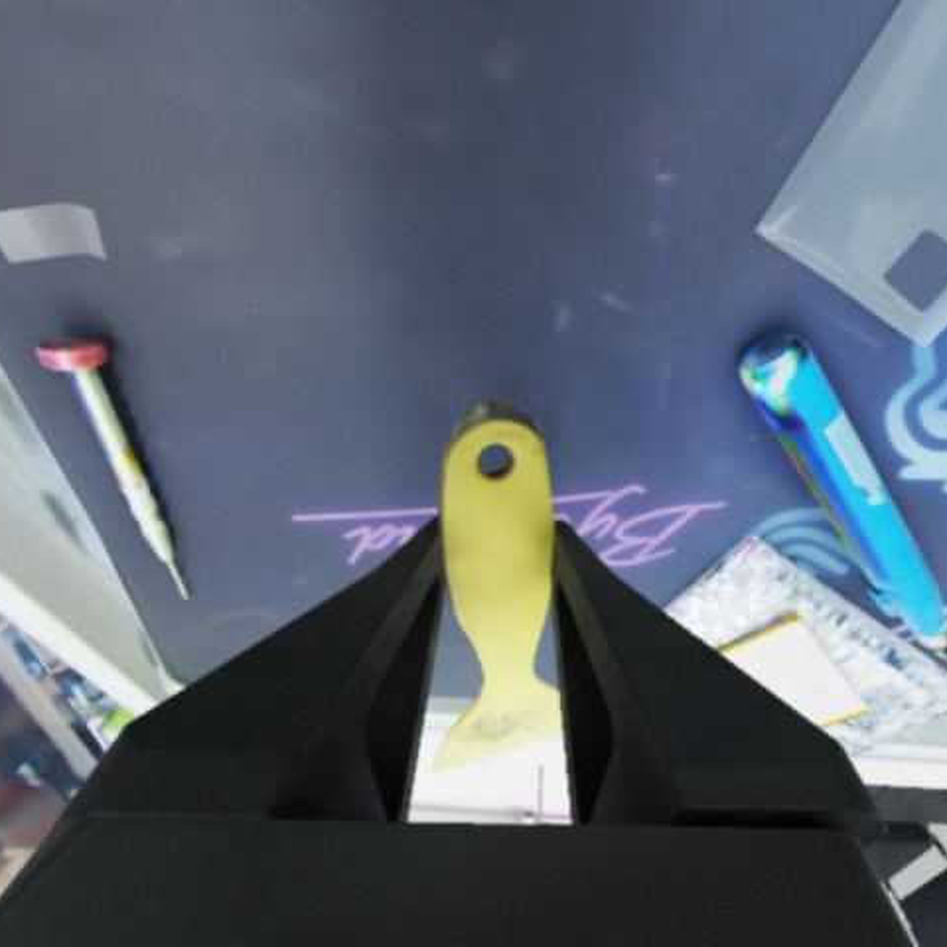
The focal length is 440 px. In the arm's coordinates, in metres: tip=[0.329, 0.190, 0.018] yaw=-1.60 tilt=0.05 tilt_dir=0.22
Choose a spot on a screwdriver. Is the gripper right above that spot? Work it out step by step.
Screwdriver: pixel (115, 440)
Where the gripper would land: (505, 448)
Gap right in the image ≈ -0.135 m
Gap up in the image ≈ 0.002 m
Image right, in the arm's axes = (cos(yaw), sin(yaw)) = (cos(-1.60), sin(-1.60)) = (-0.029, -1.000)
Image up, in the arm's axes = (-sin(yaw), cos(yaw)) = (1.000, -0.029)
Move = gap right × image right + gap up × image up = -0.135 × (-0.029, -1.000) + 0.002 × (1.000, -0.029) = (0.006, 0.135) m
Target = tip + move = (0.329, 0.190) + (0.006, 0.135) = (0.335, 0.325) m
Length of the move = √(0.006² + 0.135²) = 0.135 m
Lined up (within 0.02 m)? 0.135 ≥ 0.02, so no
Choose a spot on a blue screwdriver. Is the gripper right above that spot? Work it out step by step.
Blue screwdriver: pixel (880, 533)
Where the gripper would land: (505, 448)
Gap right in the image ≈ 0.135 m
Gap up in the image ≈ -0.018 m
Image right, in the arm's axes = (cos(yaw), sin(yaw)) = (cos(-1.60), sin(-1.60)) = (-0.029, -1.000)
Image up, in the arm's axes = (-sin(yaw), cos(yaw)) = (1.000, -0.029)
Move = gap right × image right + gap up × image up = 0.135 × (-0.029, -1.000) + (-0.018) × (1.000, -0.029) = (-0.022, -0.134) m
Target = tip + move = (0.329, 0.190) + (-0.022, -0.134) = (0.307, 0.056) m
Length of the move = √((-0.022)² + (-0.134)²) = 0.136 m
Lined up (within 0.02 m)? 0.136 ≥ 0.02, so no
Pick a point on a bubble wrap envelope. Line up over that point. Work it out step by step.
Bubble wrap envelope: pixel (904, 701)
Where the gripper would land: (505, 448)
Gap right in the image ≈ 0.208 m
Gap up in the image ≈ -0.131 m
Image right, in the arm's axes = (cos(yaw), sin(yaw)) = (cos(-1.60), sin(-1.60)) = (-0.029, -1.000)
Image up, in the arm's axes = (-sin(yaw), cos(yaw)) = (1.000, -0.029)
Move = gap right × image right + gap up × image up = 0.208 × (-0.029, -1.000) + (-0.131) × (1.000, -0.029) = (-0.137, -0.204) m
Target = tip + move = (0.329, 0.190) + (-0.137, -0.204) = (0.192, -0.014) m
Length of the move = √((-0.137)² + (-0.204)²) = 0.246 m
Lined up to begin with (within 0.02 m)? 0.246 ≥ 0.02, so no
